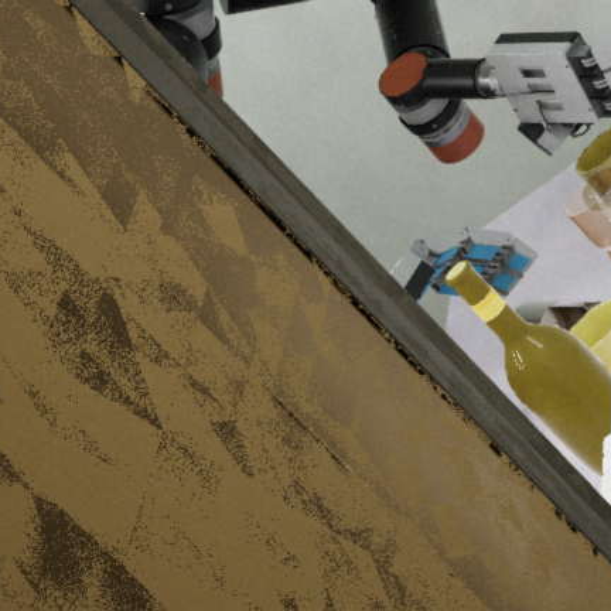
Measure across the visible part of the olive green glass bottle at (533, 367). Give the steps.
Physical size ≈ 7.9 cm
Opposite edges: (512, 389), (569, 332)
Size in the image = √((569 - 512)² + (389 - 332)²) = 81 px
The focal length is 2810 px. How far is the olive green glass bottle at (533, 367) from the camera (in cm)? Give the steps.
Depth = focal length × physical size / size in the image = 2810 × 7.9 / 81 = 274.1 cm
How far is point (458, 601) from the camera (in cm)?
164.4
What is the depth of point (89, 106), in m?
1.64
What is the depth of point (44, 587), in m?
1.32
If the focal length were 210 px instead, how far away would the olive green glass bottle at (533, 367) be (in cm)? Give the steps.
Depth = focal length × physical size / size in the image = 210 × 7.9 / 81 = 20.5 cm
